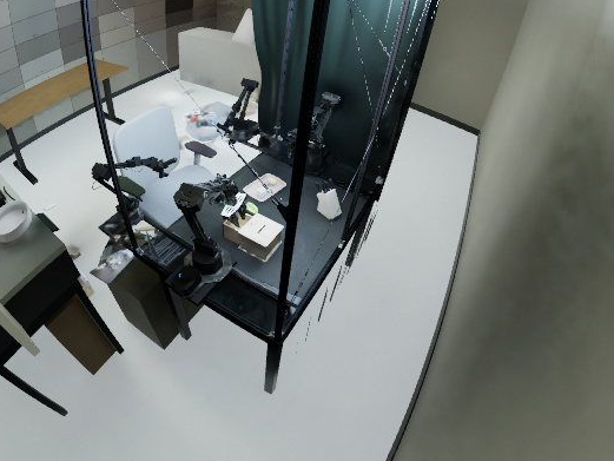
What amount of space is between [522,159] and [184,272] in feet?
6.390

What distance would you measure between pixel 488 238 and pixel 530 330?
1147mm

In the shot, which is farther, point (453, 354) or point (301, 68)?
point (301, 68)

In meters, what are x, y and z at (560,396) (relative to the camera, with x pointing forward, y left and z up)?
(0.581, -0.588, -0.396)

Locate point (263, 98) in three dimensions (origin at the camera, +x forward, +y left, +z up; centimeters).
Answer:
(218.5, 29.6, 89.1)

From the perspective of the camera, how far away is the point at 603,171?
75.6 cm

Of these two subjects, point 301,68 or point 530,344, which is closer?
point 530,344

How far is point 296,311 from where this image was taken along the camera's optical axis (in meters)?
1.343

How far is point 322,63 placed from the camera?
5.723 feet

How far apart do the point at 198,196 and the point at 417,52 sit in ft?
3.922

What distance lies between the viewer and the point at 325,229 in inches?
67.08

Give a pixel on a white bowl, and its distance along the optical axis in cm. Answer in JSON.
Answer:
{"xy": [11, 223], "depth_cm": 115.3}

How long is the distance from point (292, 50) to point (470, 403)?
76.89 inches

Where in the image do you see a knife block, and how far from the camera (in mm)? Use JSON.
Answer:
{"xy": [324, 204], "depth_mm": 1723}

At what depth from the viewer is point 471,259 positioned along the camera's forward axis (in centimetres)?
214.0

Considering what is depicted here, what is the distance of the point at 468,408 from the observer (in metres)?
1.056

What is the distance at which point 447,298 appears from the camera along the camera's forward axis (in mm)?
2321

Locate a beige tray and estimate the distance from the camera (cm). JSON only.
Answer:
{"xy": [279, 184], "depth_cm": 189.8}

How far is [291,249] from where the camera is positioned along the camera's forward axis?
87.7cm

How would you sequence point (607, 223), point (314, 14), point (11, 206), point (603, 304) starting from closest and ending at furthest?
point (314, 14) < point (603, 304) < point (607, 223) < point (11, 206)
